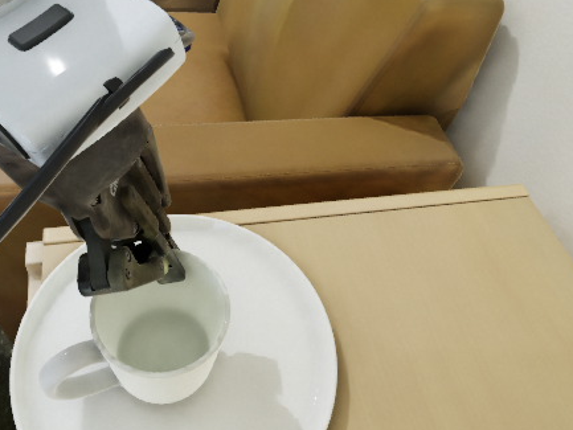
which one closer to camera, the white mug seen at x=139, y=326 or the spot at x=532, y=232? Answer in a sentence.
Of the white mug seen at x=139, y=326 and the spot at x=532, y=232, the shallower in depth is the white mug seen at x=139, y=326.
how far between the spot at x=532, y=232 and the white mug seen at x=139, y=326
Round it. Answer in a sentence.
In the real scene, the spot at x=532, y=232 and the white mug seen at x=139, y=326 are separated by 44 centimeters, point to point.
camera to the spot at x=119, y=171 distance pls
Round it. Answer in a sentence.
The camera is separated from the spot at x=119, y=171 by 21 centimeters.
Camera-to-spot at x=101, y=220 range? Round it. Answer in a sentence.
The z-distance from the camera to the spot at x=101, y=220 is 22 centimeters.
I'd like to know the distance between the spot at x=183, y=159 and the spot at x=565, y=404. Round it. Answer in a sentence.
The vector from the spot at x=183, y=159 to the spot at x=565, y=404 has a length of 46 centimeters.
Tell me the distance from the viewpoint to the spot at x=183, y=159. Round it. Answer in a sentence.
In camera coordinates, the spot at x=183, y=159 has a depth of 56 centimeters.
